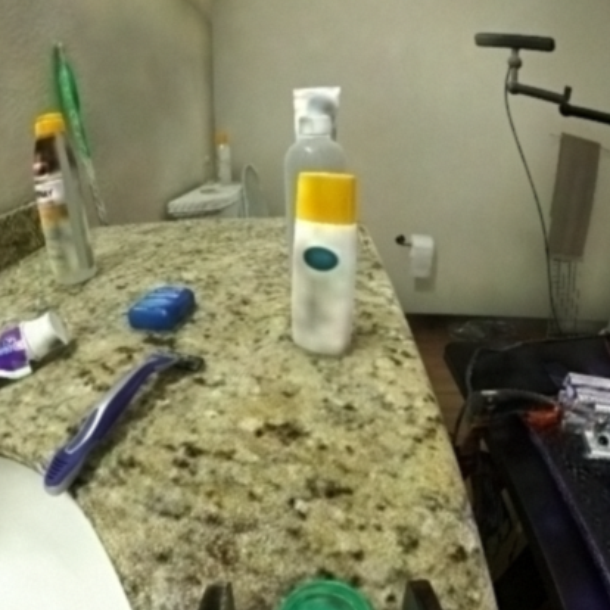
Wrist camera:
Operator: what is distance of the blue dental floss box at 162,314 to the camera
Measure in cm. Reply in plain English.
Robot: It's roughly 27.3 centimetres from the lens.
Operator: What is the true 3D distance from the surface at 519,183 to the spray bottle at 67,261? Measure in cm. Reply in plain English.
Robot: 190.0 centimetres
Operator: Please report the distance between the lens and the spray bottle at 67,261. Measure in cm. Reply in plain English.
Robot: About 36.5 centimetres from the camera.
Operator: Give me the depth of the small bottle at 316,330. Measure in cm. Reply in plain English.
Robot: 24.4 centimetres or so.
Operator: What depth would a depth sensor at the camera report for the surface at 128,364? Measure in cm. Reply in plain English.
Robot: About 24.1 centimetres.
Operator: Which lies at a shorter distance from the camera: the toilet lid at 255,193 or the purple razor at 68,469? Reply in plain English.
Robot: The purple razor is nearer.
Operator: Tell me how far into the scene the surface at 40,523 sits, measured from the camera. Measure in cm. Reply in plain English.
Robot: 19.1 centimetres from the camera.
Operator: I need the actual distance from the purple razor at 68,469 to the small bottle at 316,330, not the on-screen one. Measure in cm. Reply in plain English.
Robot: The distance is about 16.6 centimetres.
